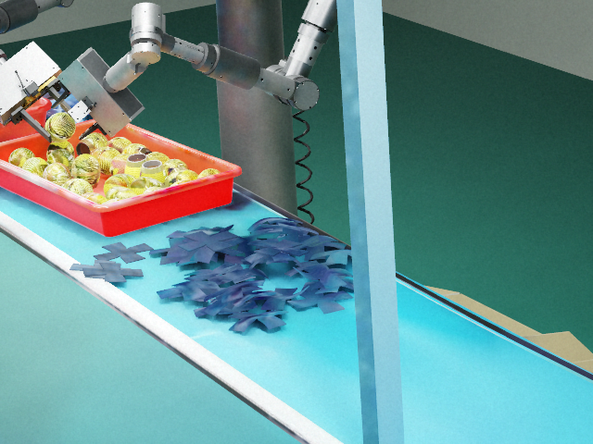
Q: Which is further off, the thin purple-blue scrap located at (328,308) or the point at (257,439)?
[A] the point at (257,439)
[B] the thin purple-blue scrap located at (328,308)
A: B
Q: So is the speckled yellow-green ornament located at (61,129) further from the camera than 20 feet, would you say?
[A] Yes
[B] No
A: B
Q: Estimate the distance from the camera to the point at (319,281).
[A] 5.2 feet
[B] 21.4 feet
[C] 10.5 feet
A: C
Q: Is the point at (242,149) further back in the scene than the point at (52,277)?
[A] Yes
[B] No
A: A
Q: what is the distance from camera to the point at (457,266) minus the distance to the point at (465,422)
[A] 13.8 feet
[B] 5.1 feet
[C] 8.4 feet
[D] 3.1 feet
A: C
Q: Now find how far the speckled yellow-green ornament located at (61,129) is from the point at (465,422).
[A] 7.7 feet
[B] 4.1 feet
A: B
Q: depth from camera for the point at (566,425)
[A] 4.6 feet
[B] 8.8 feet
A: B
